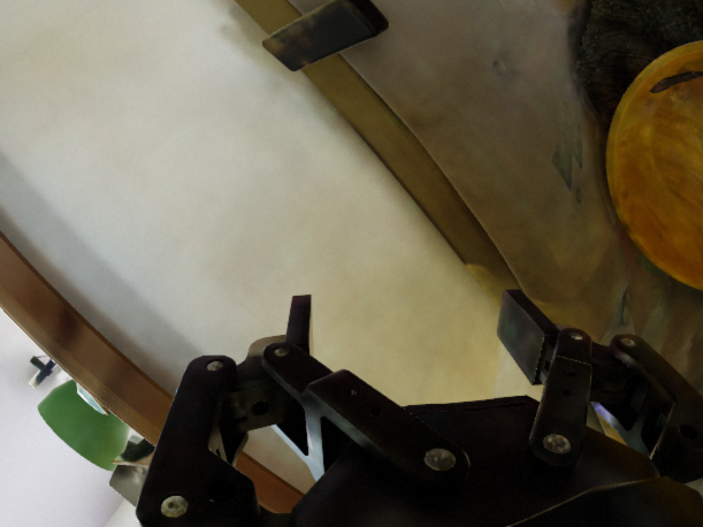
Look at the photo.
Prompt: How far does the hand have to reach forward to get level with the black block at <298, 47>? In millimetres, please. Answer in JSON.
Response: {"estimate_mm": 229}

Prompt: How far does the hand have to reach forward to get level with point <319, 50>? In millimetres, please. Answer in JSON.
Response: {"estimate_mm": 217}

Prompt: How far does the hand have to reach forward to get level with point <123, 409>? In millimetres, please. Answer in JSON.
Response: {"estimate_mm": 50}

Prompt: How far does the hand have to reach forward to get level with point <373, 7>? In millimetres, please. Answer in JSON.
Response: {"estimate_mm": 185}

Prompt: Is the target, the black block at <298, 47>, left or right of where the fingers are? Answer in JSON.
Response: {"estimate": "left"}

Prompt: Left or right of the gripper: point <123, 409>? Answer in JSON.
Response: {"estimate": "left"}

